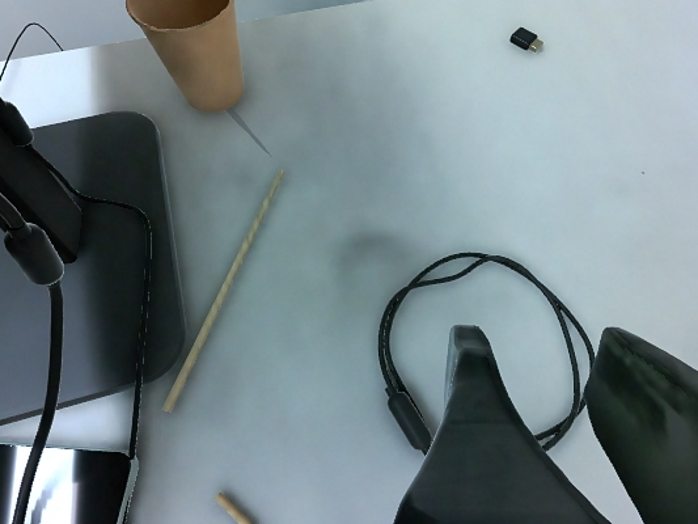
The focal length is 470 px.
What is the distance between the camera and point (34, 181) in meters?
0.284

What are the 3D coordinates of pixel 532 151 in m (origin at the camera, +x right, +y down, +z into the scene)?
(0.148, -0.089, 0.377)

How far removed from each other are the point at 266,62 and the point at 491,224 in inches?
9.79

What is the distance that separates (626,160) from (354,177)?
0.218 metres

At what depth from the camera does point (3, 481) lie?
0.881 ft

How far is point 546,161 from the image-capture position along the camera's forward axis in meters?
0.372

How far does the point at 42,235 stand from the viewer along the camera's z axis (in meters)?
0.197

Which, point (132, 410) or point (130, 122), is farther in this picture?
point (130, 122)

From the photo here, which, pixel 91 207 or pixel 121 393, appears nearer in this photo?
pixel 121 393

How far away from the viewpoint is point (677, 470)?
8.4 centimetres

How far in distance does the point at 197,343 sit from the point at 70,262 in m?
0.106

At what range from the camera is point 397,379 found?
294 millimetres

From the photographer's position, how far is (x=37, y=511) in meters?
0.261

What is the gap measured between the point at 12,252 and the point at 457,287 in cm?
25.0

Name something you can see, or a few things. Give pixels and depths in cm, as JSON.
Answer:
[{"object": "small black adapter", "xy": [525, 38], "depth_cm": 42.2}, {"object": "wooden chopstick", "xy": [198, 345], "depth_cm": 30.5}, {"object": "coiled black cable", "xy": [413, 418], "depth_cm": 27.4}]

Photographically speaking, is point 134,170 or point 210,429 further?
point 134,170

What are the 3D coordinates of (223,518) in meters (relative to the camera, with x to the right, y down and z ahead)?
(-0.070, 0.144, 0.266)

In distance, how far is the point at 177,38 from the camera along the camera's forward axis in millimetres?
325
